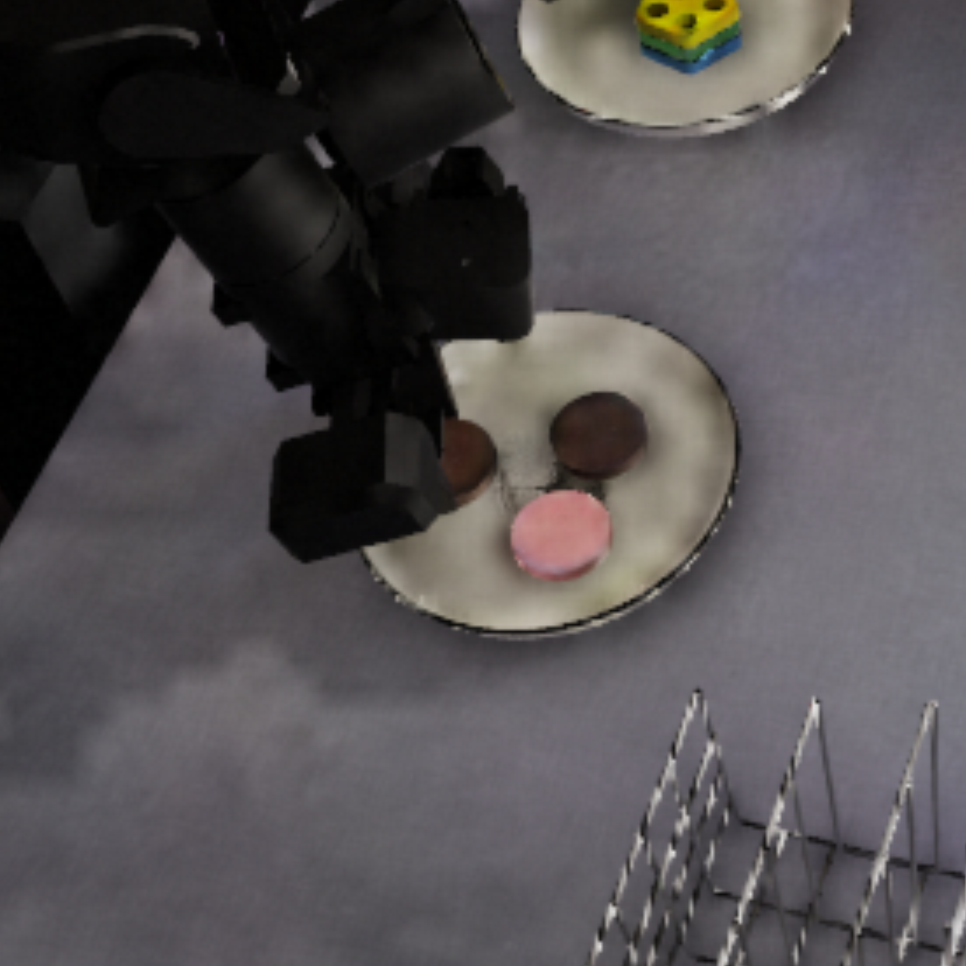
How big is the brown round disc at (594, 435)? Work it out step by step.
True span ≈ 4.7 cm
Edge pixels: (549, 435), (651, 435)
Span in the image = 651 - 549 = 102 px
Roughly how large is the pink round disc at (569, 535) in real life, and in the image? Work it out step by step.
True span ≈ 4.4 cm
Edge pixels: (511, 535), (611, 535)
Span in the image = 611 - 511 = 100 px
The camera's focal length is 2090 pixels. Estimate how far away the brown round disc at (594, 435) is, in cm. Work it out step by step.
Depth = focal length × true span / span in the image = 2090 × 4.7 / 102 = 96.3 cm
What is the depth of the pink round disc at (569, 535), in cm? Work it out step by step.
Depth = focal length × true span / span in the image = 2090 × 4.4 / 100 = 92.0 cm
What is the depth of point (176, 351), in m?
1.029
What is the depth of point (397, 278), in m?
0.782
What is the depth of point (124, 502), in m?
0.978
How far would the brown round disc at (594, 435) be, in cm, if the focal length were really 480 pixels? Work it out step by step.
Depth = focal length × true span / span in the image = 480 × 4.7 / 102 = 22.1 cm
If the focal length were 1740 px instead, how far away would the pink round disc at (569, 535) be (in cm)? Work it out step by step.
Depth = focal length × true span / span in the image = 1740 × 4.4 / 100 = 76.6 cm
